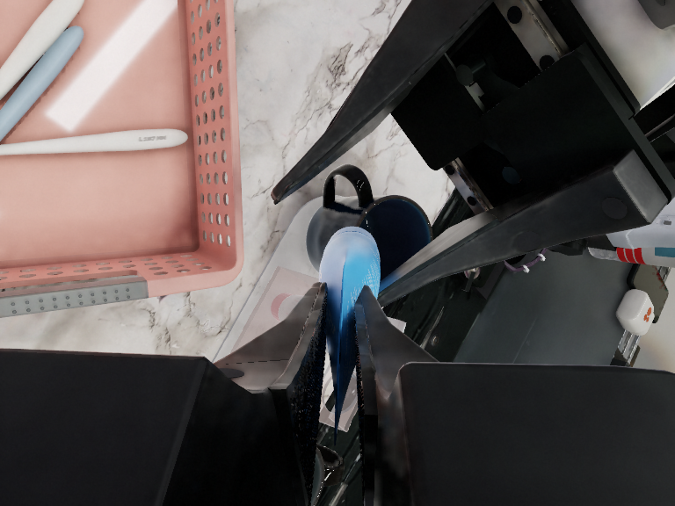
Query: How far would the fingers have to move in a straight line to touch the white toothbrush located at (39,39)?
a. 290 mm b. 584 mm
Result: a
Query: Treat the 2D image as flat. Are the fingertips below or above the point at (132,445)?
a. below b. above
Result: b
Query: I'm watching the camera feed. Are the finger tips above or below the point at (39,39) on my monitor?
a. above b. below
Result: b
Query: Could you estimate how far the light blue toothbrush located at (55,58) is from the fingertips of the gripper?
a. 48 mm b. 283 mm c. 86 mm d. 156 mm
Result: b
